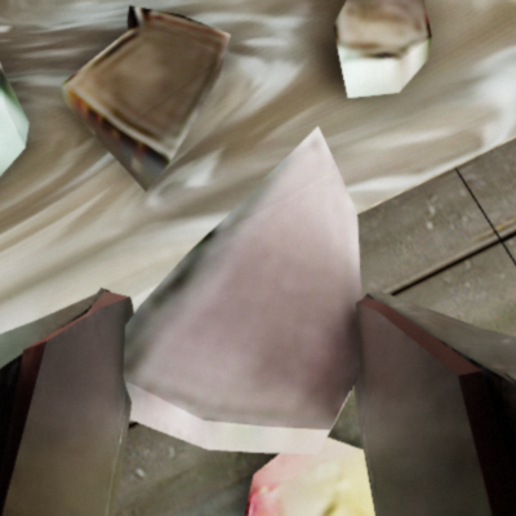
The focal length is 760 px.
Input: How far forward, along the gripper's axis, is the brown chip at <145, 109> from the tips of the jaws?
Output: About 7.0 centimeters.
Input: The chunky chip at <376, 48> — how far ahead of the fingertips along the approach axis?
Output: 8.1 centimeters more.
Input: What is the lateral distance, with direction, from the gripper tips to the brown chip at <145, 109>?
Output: It's 2.2 centimeters to the left.
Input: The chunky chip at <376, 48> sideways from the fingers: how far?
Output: Something like 3.3 centimeters to the right.
